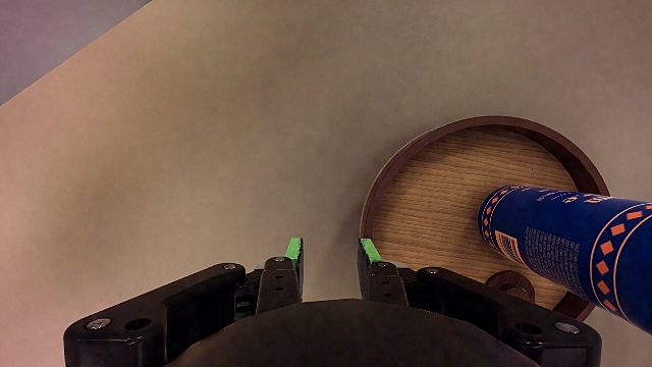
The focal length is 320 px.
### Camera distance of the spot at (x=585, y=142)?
0.285 m

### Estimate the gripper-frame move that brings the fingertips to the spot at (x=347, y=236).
Right by 0.019 m, down by 0.015 m and forward by 0.116 m

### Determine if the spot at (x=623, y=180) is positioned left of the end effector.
No

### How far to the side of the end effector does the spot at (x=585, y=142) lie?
Right by 0.230 m

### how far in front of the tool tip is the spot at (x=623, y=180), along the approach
0.115 m

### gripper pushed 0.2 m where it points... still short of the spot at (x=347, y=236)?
No

